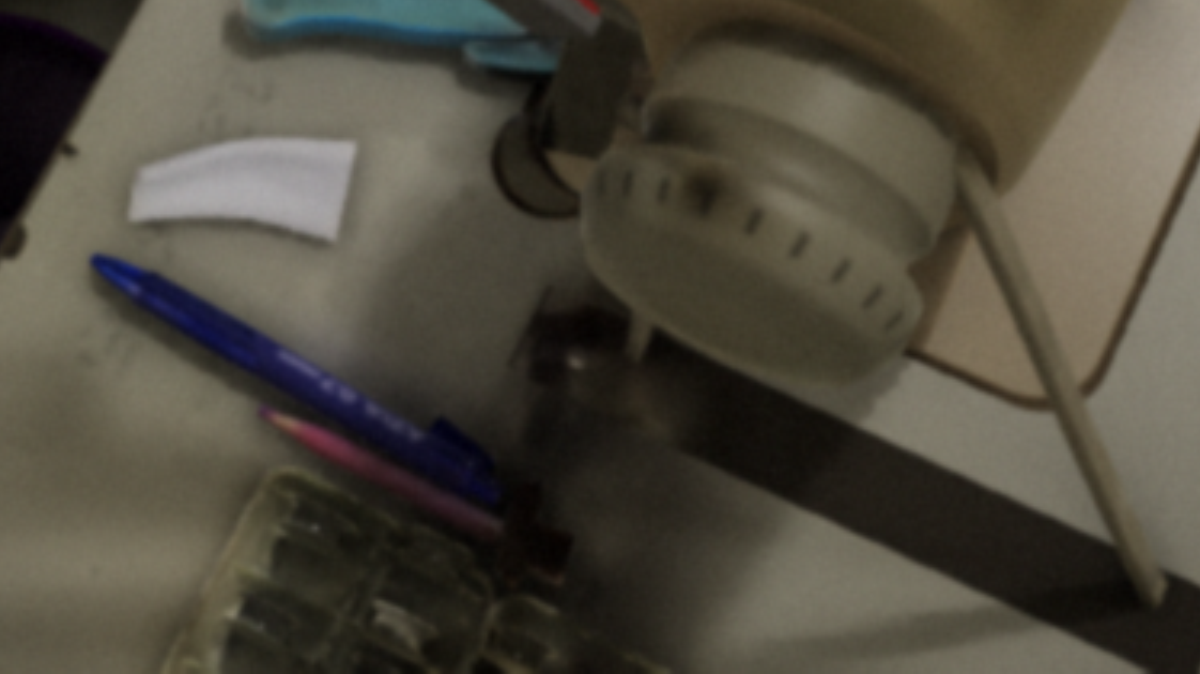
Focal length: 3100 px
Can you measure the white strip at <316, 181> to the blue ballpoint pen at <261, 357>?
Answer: Around 2.3 inches.
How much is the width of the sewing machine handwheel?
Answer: Around 2.7 inches.
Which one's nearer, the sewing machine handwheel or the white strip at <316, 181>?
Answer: The sewing machine handwheel.
